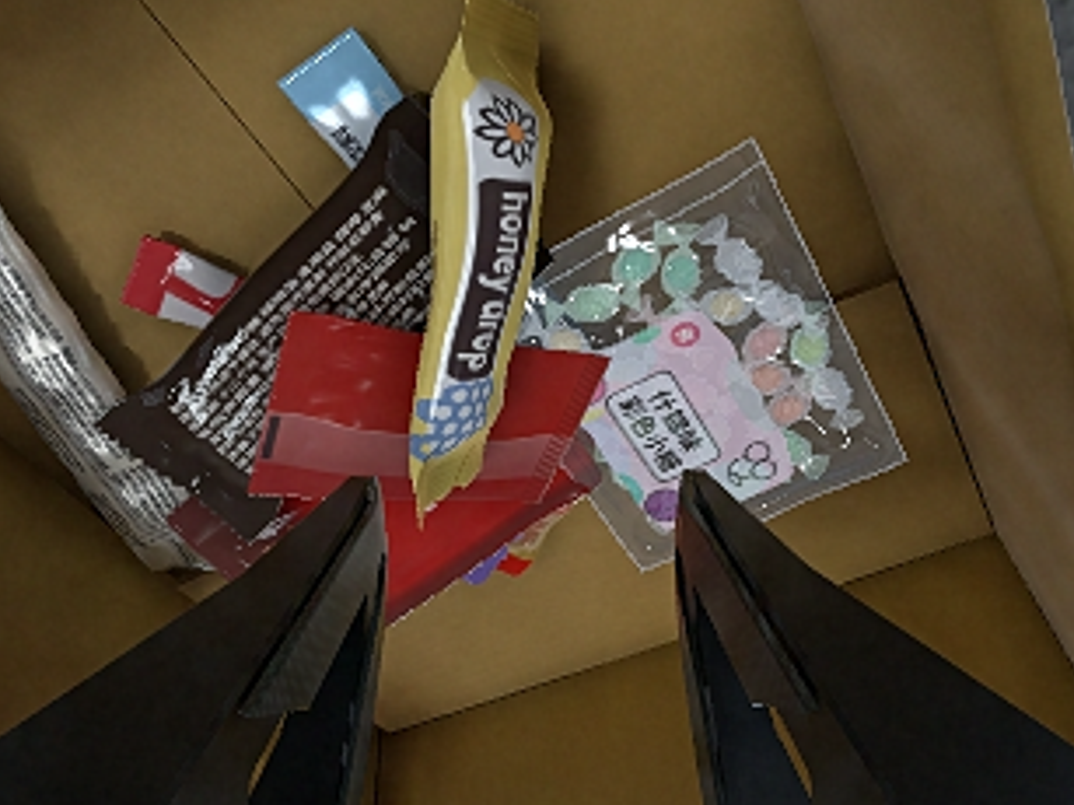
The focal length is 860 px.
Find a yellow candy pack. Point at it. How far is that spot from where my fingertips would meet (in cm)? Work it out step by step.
Where the fingertips would meet: pixel (534, 519), depth ≈ 13.2 cm
Yellow candy pack: pixel (509, 110), depth ≈ 17.4 cm
Forward = object depth - fingertip depth = 17.4 - 13.2 = 4.2 cm
Right of the fingertips ≈ -0.5 cm
Down from the fingertips ≈ -7.4 cm
Total distance = √(forward² + right² + down²) = √(4.2² + (-0.5)² + (-7.4)²) = 8.5 cm
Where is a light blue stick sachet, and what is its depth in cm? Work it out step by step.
Position in the image: (334, 85)
Opposite edges: (312, 125), (384, 68)
Apparent size = √((384 - 312)² + (125 - 68)²) = 92 px
Real size ≈ 2.2 cm
Depth = focal length × real size / apparent size = 860 × 2.2 / 92 = 20.6 cm
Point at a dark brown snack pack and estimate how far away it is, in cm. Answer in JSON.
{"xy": [218, 411], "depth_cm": 20.7}
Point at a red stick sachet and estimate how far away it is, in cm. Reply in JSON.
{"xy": [190, 288], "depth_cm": 22.7}
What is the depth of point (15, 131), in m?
0.210
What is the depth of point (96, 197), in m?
0.221
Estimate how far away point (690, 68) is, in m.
0.200
